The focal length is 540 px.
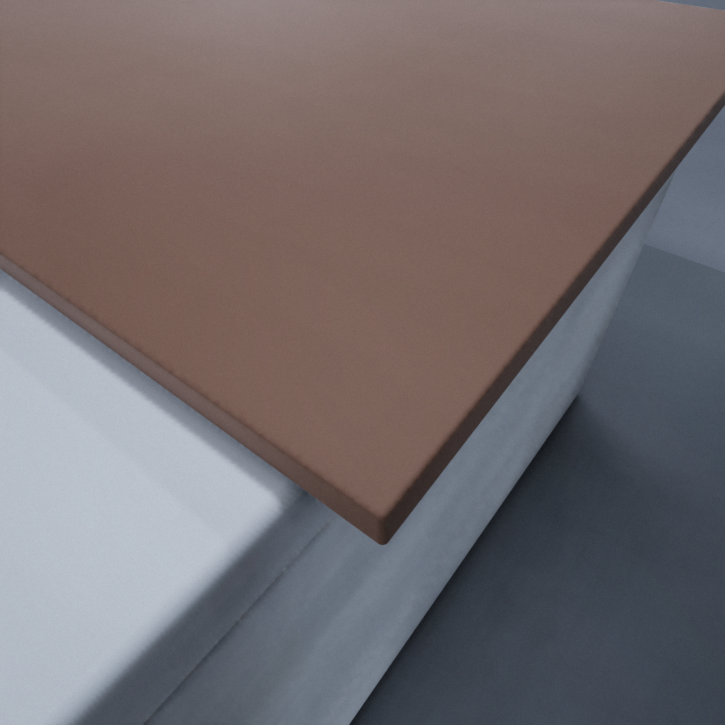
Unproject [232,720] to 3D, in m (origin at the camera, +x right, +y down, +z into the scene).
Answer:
(-0.053, 0.146, 0.219)

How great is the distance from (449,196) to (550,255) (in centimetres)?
5.4

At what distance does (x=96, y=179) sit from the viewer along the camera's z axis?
0.249 m

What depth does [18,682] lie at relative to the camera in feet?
0.407

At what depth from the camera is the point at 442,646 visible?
52.5 centimetres

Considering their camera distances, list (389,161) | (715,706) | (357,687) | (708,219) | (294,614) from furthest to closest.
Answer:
1. (708,219)
2. (715,706)
3. (357,687)
4. (389,161)
5. (294,614)

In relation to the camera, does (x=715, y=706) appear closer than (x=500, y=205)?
No

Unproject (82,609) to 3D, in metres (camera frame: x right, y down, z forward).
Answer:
(-0.070, 0.062, 0.135)

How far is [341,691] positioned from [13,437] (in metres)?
0.307

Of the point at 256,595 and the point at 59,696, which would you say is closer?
the point at 59,696

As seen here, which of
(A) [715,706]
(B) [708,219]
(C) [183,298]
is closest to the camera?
(C) [183,298]

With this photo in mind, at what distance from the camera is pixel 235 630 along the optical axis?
178mm

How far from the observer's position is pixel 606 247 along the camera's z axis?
0.214 metres

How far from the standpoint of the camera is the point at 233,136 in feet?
0.905

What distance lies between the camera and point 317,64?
1.130 ft

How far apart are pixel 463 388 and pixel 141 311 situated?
0.368ft

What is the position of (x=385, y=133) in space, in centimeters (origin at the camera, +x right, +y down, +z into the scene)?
(1.2, -11.7, 27.4)

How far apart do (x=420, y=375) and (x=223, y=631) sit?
9.7cm

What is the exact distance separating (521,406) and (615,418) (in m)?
0.359

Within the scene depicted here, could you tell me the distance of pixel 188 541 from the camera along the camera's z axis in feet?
0.480

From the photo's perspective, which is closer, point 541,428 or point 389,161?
point 389,161

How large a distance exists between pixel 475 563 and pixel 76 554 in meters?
0.505

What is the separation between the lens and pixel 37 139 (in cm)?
27.9
